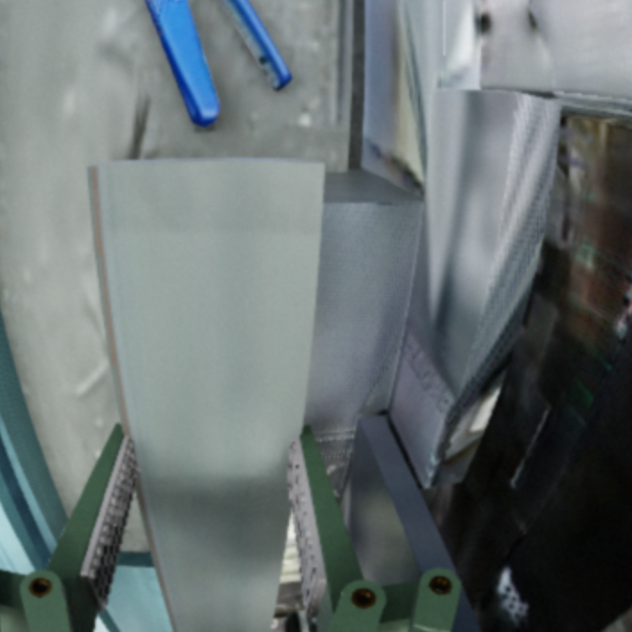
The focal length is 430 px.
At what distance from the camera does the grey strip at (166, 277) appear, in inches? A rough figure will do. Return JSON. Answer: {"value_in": 5}
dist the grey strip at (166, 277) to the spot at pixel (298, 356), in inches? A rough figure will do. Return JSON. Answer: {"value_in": 2}
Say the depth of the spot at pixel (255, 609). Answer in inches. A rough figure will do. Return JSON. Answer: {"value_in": 9}
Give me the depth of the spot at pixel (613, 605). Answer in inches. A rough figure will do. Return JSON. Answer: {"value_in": 6}
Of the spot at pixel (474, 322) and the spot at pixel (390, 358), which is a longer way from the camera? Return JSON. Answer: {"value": "spot at pixel (390, 358)"}
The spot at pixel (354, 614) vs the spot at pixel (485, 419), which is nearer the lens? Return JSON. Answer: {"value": "spot at pixel (354, 614)"}
